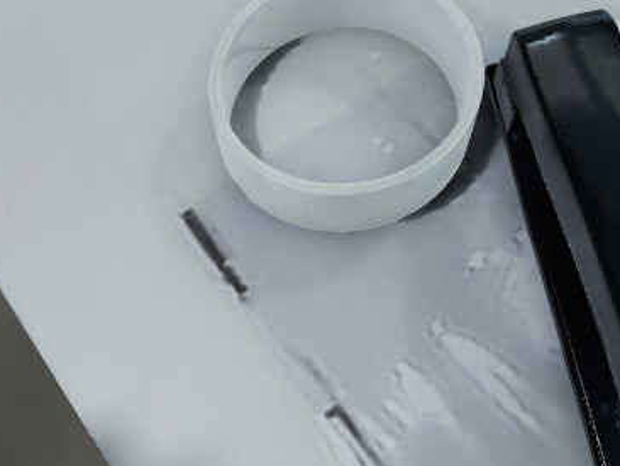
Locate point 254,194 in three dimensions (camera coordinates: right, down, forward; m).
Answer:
(-0.021, -0.015, 0.302)

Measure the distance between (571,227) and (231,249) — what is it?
0.120 metres

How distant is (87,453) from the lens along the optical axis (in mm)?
1005

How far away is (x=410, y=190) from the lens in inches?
11.26

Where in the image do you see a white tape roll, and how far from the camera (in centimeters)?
[459, 61], 30.7 centimeters

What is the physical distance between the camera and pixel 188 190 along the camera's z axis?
316mm

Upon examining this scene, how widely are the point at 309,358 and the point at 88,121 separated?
0.456 feet

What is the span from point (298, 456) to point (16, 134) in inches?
7.13

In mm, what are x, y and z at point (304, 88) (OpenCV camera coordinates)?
(-3, -58, 330)

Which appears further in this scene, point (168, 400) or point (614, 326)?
point (168, 400)

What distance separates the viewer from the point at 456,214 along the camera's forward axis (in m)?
0.306

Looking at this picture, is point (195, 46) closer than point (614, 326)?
No

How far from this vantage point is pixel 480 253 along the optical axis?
30.0 centimetres

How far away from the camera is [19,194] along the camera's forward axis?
0.320 meters

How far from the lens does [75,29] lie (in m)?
0.348

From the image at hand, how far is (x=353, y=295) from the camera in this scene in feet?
0.972

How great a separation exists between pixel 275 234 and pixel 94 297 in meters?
0.075
